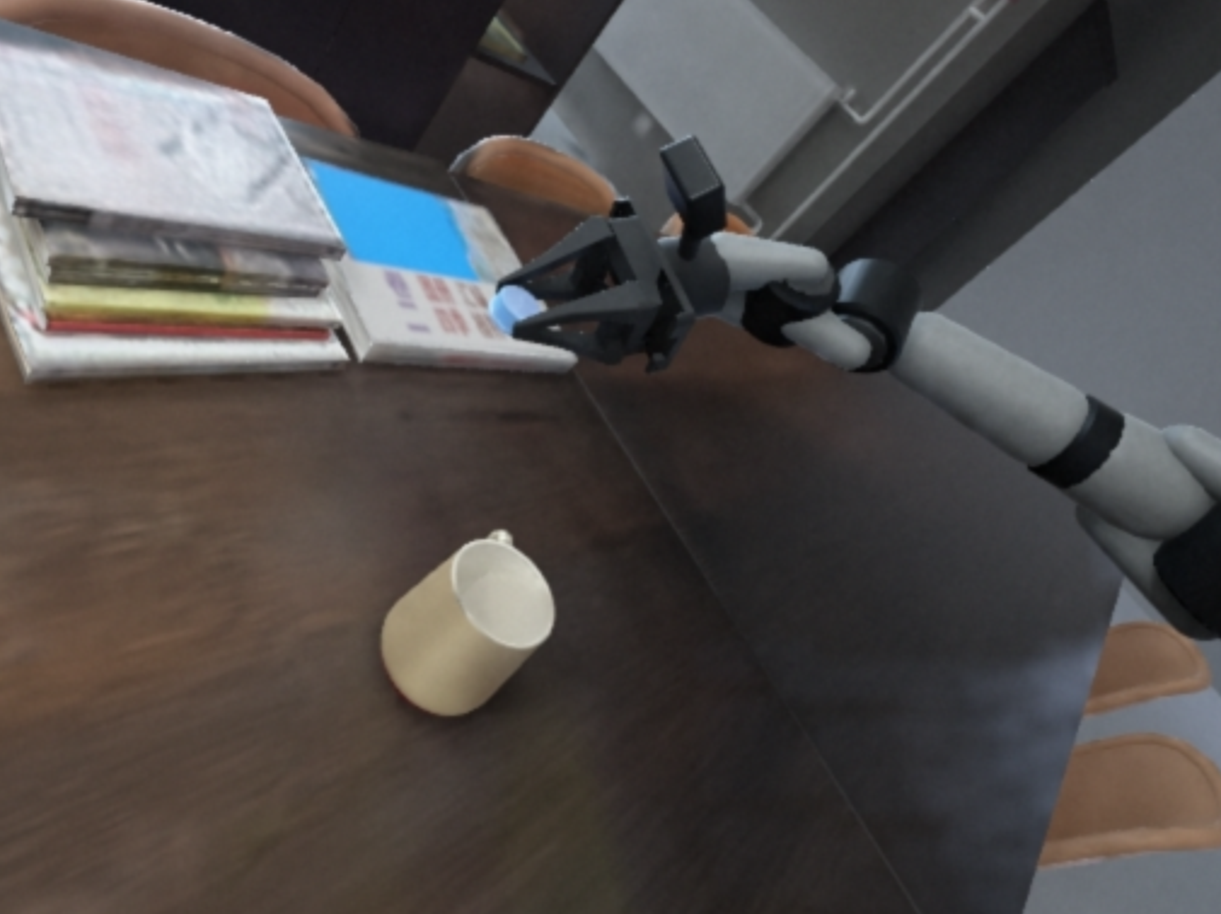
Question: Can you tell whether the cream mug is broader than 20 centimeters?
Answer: nope

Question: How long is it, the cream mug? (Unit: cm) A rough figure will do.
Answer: around 12 centimeters

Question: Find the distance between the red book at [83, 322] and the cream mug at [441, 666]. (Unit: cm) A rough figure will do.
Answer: around 34 centimeters

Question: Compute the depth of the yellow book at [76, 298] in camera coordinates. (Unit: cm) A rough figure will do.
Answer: around 50 centimeters

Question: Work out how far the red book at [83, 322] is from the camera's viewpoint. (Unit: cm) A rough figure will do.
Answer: around 50 centimeters

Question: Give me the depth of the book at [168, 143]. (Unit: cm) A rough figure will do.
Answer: around 60 centimeters

